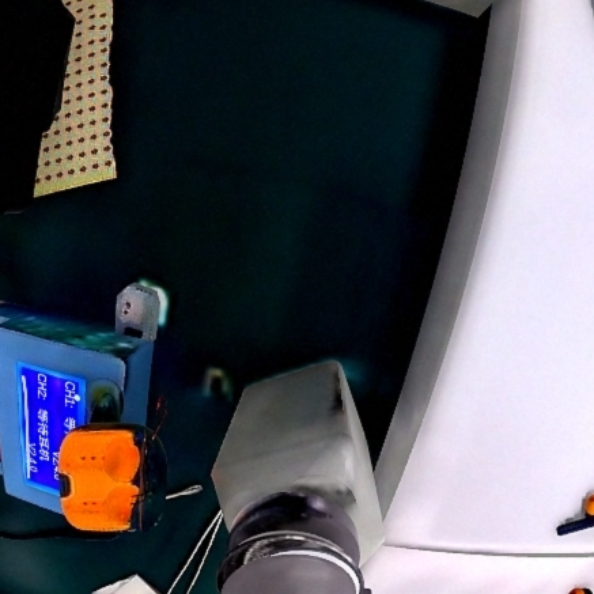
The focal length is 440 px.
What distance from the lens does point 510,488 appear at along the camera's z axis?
7.12 inches

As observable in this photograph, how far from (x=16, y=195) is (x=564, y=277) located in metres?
0.204

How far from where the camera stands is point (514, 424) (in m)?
0.174

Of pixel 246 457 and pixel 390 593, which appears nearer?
pixel 246 457

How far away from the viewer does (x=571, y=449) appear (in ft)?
0.582

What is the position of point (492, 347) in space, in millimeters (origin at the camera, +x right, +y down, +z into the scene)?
(81, 20, 168)

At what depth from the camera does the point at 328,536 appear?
117mm

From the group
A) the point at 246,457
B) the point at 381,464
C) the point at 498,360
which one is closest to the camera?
the point at 246,457

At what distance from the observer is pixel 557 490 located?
0.182m

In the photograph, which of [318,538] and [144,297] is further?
[144,297]

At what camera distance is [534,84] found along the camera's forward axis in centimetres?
14.8

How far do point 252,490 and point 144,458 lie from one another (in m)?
0.057

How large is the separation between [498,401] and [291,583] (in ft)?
0.398

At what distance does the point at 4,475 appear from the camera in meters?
0.195

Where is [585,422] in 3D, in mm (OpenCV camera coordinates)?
(142, 58, 175)

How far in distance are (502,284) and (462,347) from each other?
0.030 m

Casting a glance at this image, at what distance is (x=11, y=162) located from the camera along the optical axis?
102mm
